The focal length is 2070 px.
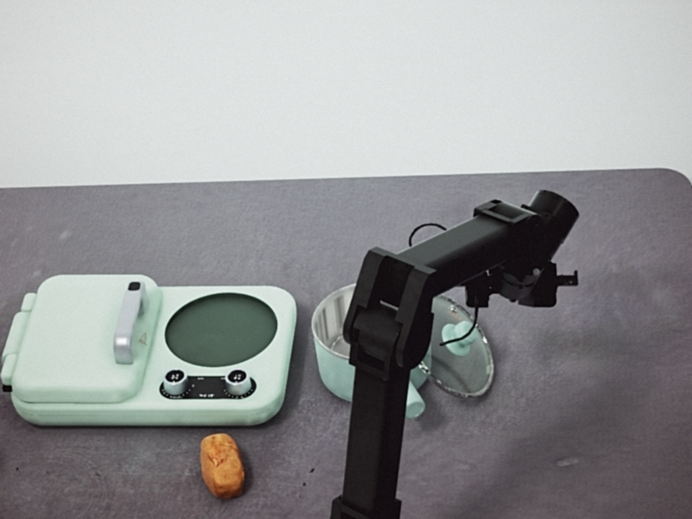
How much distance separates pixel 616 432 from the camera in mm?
2731

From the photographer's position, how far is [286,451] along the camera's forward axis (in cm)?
275.3

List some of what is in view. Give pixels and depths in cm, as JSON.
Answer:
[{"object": "orange brown food", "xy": [225, 458], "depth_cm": 268.4}, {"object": "green breakfast machine", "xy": [158, 342], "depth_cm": 285.8}]

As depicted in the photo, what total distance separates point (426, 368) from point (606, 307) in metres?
0.334

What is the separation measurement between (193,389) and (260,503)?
0.194 meters

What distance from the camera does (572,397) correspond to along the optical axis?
279.0 cm

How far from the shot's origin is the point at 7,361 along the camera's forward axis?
2811mm

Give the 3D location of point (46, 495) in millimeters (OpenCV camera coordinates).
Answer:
(-395, 311, 2726)

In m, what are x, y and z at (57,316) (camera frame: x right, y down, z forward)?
(-0.401, 0.079, 2.868)

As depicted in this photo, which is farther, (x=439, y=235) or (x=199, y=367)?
(x=199, y=367)

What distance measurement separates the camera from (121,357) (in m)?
2.774

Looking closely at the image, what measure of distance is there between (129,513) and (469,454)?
0.451 meters

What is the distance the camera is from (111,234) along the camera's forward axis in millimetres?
3147

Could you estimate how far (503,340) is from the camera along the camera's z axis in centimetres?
288.9

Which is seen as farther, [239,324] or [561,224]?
[239,324]

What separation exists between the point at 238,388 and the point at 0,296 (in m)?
0.490

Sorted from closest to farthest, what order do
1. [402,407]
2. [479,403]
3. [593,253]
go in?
[402,407], [479,403], [593,253]

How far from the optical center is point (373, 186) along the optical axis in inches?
125.49
